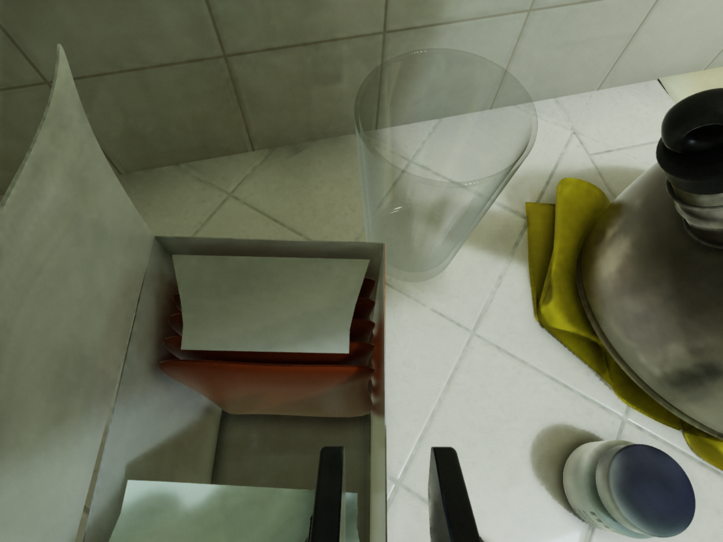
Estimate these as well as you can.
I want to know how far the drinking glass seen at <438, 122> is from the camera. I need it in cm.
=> approximately 24.8 cm
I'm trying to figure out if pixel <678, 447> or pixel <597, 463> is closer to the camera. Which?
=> pixel <597, 463>
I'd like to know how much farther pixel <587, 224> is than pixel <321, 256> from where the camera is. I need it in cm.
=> approximately 11.8 cm
